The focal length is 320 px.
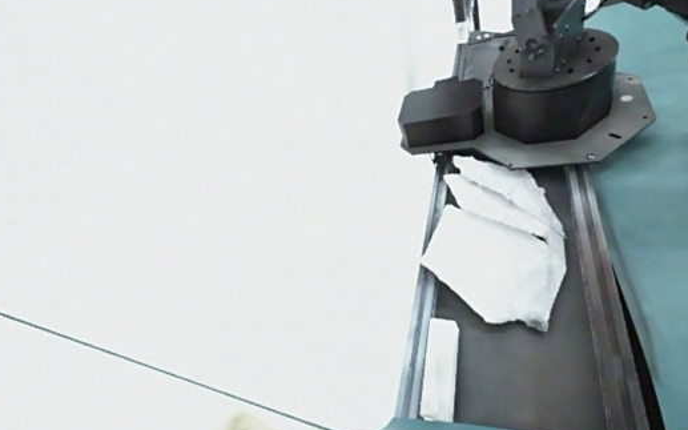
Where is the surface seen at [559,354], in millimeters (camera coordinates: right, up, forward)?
(198, -123, 271)

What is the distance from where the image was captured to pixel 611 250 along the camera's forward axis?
29.4 cm

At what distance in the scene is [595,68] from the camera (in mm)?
315

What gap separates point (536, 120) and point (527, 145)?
0.037 metres

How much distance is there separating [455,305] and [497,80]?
270mm

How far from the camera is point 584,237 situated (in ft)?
0.993

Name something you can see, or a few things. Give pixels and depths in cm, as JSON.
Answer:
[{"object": "white elongated block", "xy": [433, 392], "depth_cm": 27.2}]

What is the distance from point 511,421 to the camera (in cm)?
25.7

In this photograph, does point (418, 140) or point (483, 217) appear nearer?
point (483, 217)

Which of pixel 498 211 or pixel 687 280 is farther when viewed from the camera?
pixel 498 211

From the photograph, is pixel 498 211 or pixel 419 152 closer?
pixel 498 211

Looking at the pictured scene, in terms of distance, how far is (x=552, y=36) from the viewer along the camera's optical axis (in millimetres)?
302

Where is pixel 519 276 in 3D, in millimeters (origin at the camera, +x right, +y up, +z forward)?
(190, -63, 318)

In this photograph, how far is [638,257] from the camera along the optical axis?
282 millimetres

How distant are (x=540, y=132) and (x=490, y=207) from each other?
0.356ft

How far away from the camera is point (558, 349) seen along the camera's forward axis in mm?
273

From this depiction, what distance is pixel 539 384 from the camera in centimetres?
26.4

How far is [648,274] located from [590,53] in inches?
9.30
